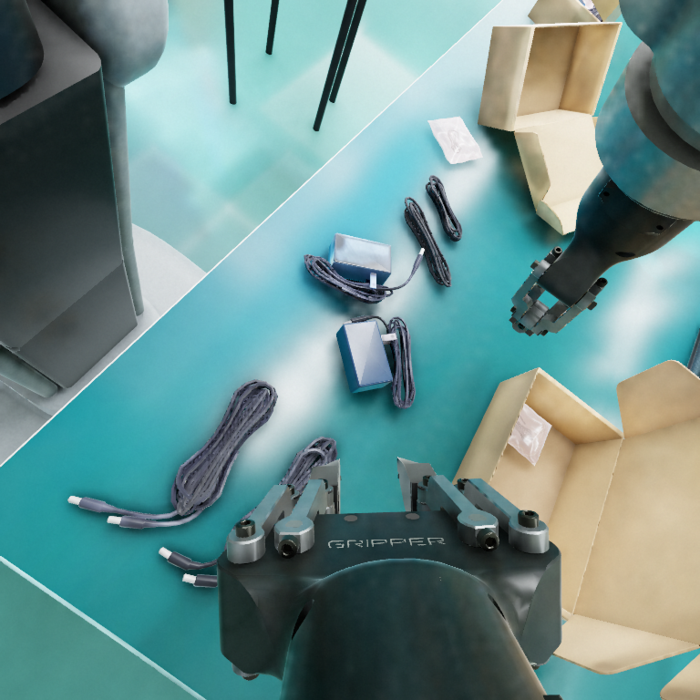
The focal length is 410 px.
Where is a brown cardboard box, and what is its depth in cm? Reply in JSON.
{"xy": [545, 61], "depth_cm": 53.5}
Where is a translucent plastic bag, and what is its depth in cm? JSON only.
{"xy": [449, 141], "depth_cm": 48.0}
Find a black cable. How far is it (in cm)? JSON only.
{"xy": [419, 224], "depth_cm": 42.7}
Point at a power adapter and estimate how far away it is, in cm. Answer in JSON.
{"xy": [343, 259], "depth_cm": 37.3}
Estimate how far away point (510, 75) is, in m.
0.471
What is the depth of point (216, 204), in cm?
121.8
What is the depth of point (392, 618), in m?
0.068
